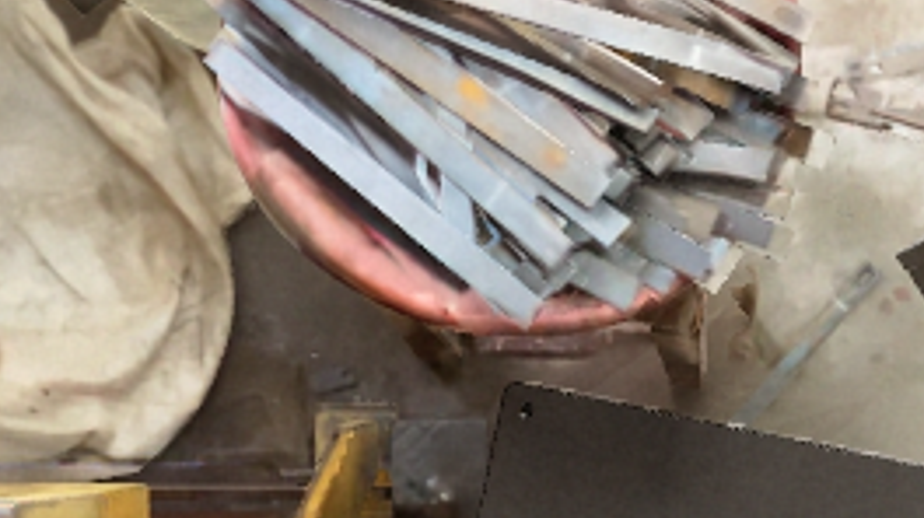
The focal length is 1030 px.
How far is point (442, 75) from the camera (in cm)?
64.6
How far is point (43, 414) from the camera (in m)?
1.214
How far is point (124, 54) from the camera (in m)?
1.210
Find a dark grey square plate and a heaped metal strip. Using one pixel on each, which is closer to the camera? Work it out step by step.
Dark grey square plate: pixel (449, 481), depth ≈ 108.2 cm
Heaped metal strip: pixel (617, 225), depth ≈ 65.4 cm
Comparison: 65.4 < 108.2
Answer: heaped metal strip
